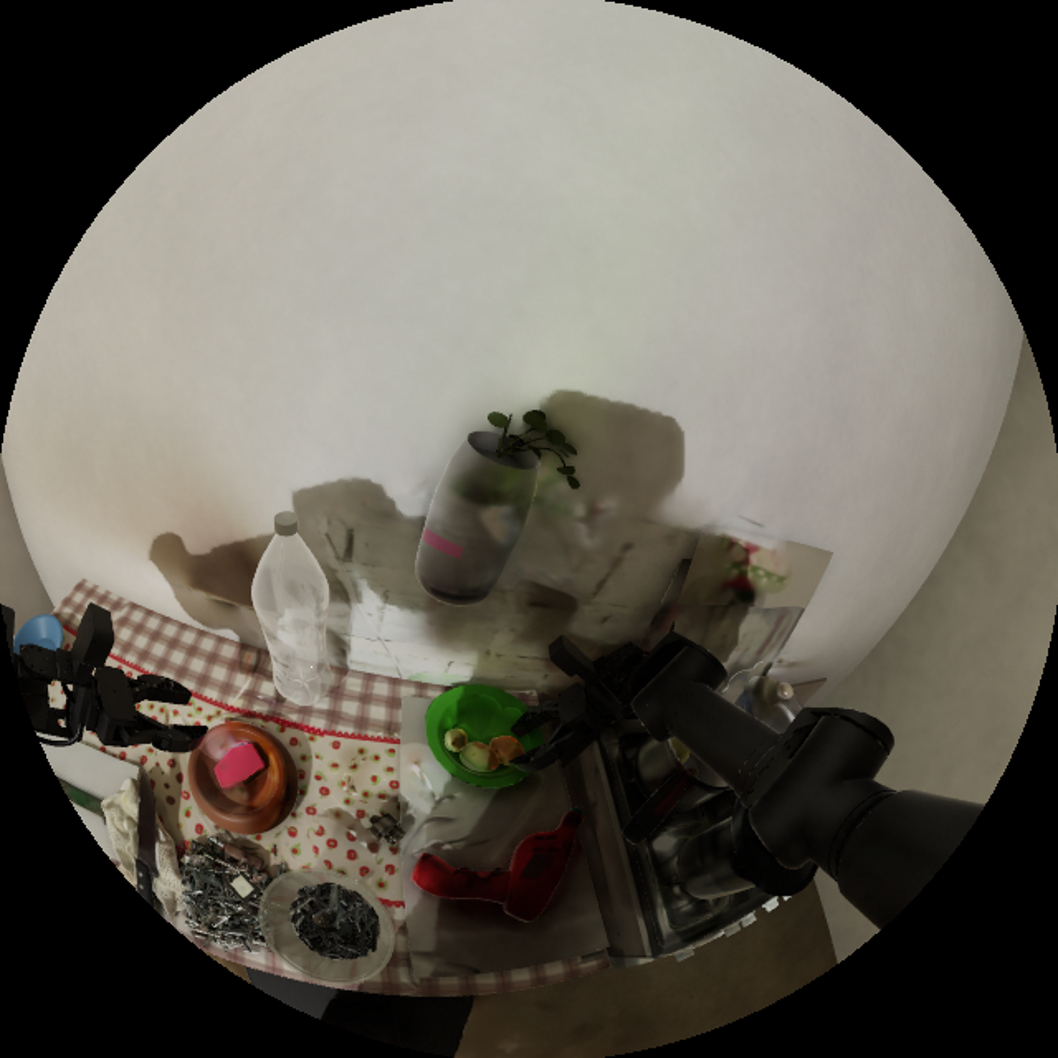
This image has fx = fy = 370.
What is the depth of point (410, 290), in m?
0.31
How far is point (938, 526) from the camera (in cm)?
77.1
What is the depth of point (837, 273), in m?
0.32
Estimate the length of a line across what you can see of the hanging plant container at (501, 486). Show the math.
Real span ≈ 23.2 cm
Opposite edges: (420, 584), (549, 430)
Apparent span = √((549 − 420)² + (584 − 430)²) = 201 px
